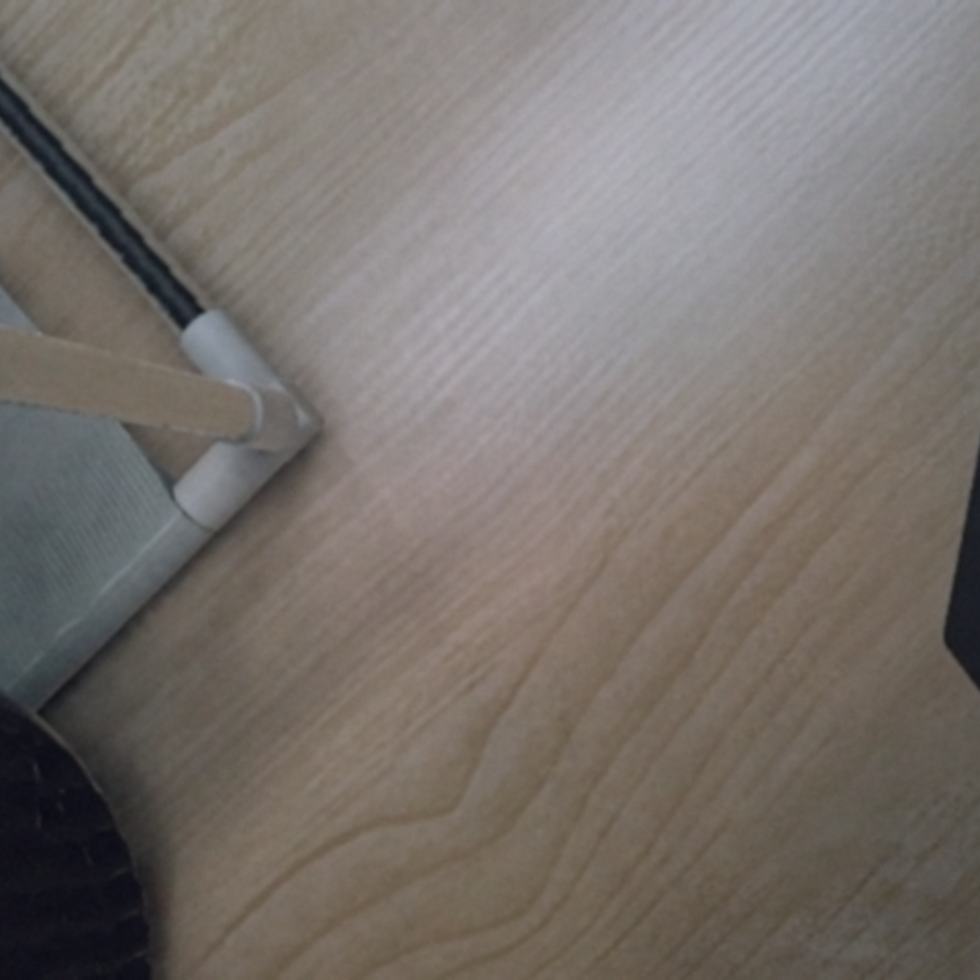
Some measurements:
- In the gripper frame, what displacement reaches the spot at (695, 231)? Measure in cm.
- Right: 4.5 centimetres, down: 1.0 centimetres, forward: 14.7 centimetres.
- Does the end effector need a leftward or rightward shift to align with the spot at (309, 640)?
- Left.
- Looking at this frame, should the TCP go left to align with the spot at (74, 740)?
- Yes.
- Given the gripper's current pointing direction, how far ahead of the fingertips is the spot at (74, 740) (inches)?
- 5.2 inches.
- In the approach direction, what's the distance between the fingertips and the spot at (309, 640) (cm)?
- 13.1 centimetres.
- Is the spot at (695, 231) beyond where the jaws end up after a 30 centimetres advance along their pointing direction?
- No.
